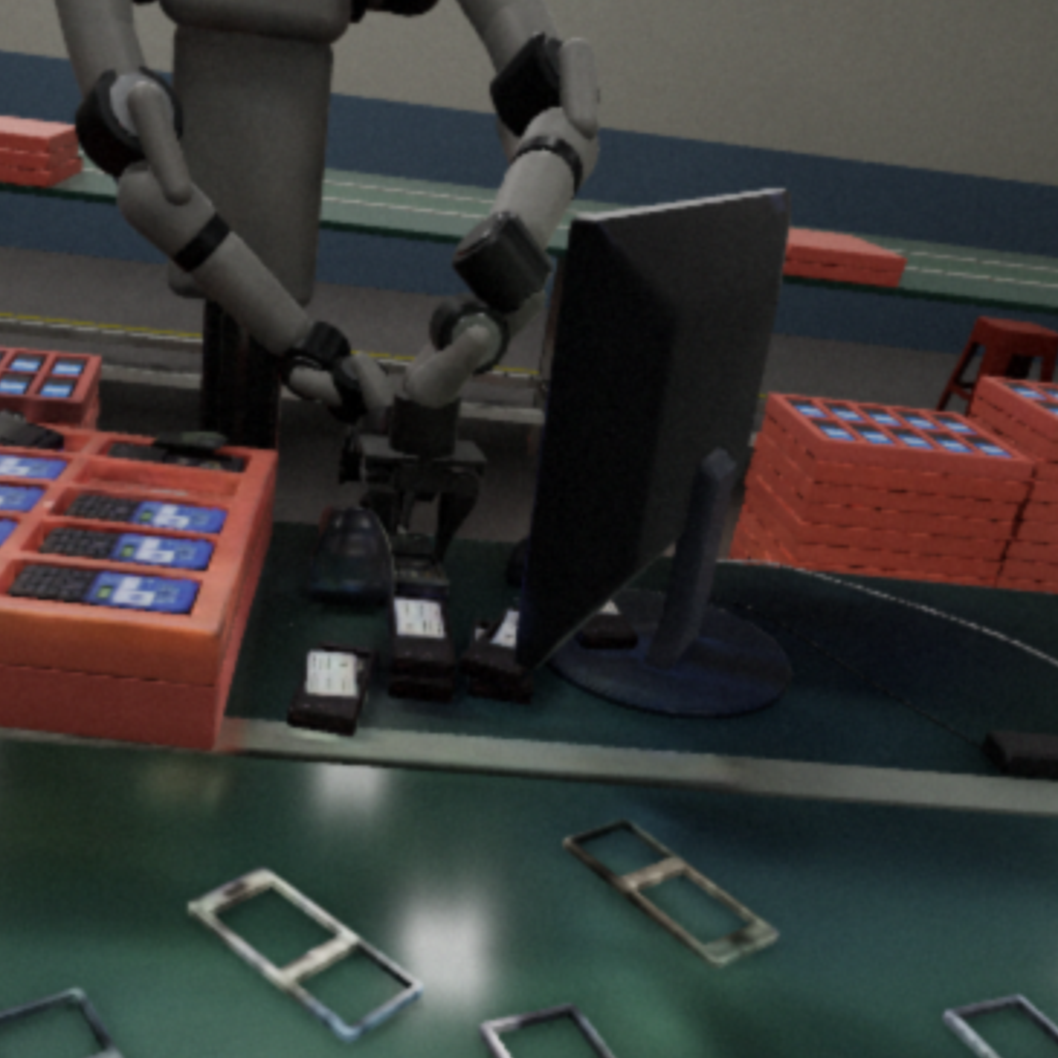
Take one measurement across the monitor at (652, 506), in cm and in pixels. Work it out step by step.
True size ≈ 35.5 cm
Edges: (652, 205), (652, 713)
Size in the image = 713 - 205 = 508 px
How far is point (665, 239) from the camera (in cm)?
73.9
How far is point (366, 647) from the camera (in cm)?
90.2
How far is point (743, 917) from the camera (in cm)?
69.0
